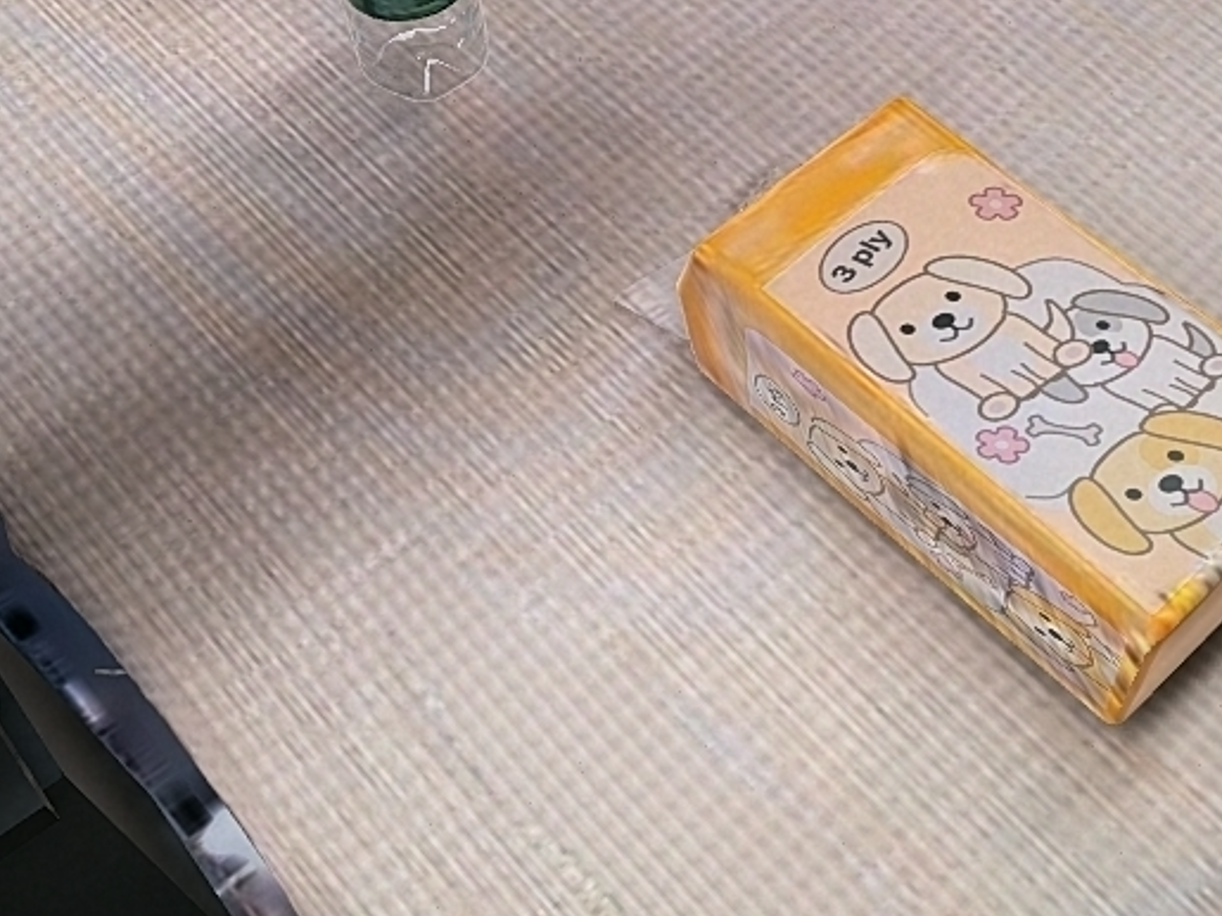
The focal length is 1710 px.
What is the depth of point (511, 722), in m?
0.685
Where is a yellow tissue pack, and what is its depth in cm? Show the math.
Pixel: (1147, 423)
Edges: (870, 518), (1106, 244)
Size in the image = √((1106 − 870)² + (518 − 244)²) = 362 px
Actual size ≈ 14.8 cm
Depth = focal length × actual size / size in the image = 1710 × 14.8 / 362 = 69.9 cm
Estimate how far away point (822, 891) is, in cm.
65.2
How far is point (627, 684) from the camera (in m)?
0.694
